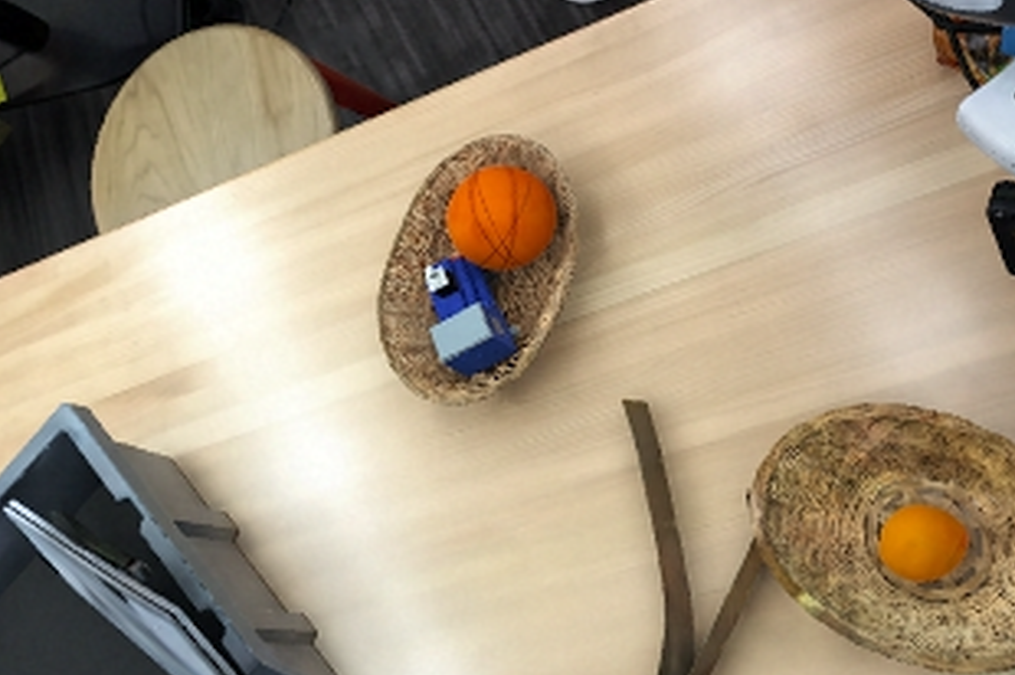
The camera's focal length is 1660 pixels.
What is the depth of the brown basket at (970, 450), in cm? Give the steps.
Real span ~ 17.6 cm
Opposite edges: (883, 655), (962, 418)
Span in pixels = sqrt((962 - 883)**2 + (655 - 418)**2) = 250 px
Distance from the camera = focal length * real span / span in pixels = 1660 * 17.6 / 250 = 116.9 cm
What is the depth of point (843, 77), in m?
1.29
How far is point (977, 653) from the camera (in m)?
1.16
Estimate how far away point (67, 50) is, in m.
2.63
